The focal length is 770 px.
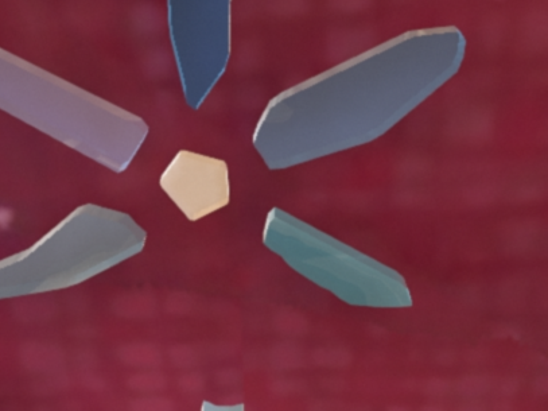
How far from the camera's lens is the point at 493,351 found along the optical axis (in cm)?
13.2

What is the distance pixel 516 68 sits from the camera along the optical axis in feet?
0.365

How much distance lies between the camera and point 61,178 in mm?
117

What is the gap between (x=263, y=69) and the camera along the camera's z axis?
0.363 feet

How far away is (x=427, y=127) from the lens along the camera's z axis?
0.115 m

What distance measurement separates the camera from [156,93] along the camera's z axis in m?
0.112

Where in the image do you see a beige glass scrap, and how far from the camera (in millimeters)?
[190, 178], 113 millimeters

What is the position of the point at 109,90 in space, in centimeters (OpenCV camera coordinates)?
(-2.4, -1.7, 11.1)

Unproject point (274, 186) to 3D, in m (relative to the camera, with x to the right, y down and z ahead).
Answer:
(0.000, -0.003, 0.118)

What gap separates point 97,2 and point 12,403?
0.239 feet

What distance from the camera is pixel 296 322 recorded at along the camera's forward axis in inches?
5.06

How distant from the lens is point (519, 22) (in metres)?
0.109
